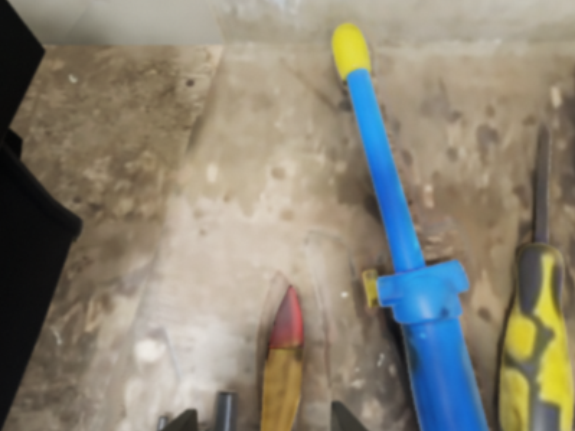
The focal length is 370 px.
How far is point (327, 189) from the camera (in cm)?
20.6
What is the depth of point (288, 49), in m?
0.24
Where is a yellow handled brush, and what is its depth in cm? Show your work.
Position in the image: (283, 412)
Edge pixels: (264, 386), (300, 389)
Size in the image = sqrt((300 - 264)^2 + (389 - 386)^2) = 36 px
True size: about 1.7 cm
Depth = focal length * true size / size in the image = 370 * 1.7 / 36 = 17.5 cm
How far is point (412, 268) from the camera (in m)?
0.17
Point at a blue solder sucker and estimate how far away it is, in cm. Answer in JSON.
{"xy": [418, 293], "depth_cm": 16.0}
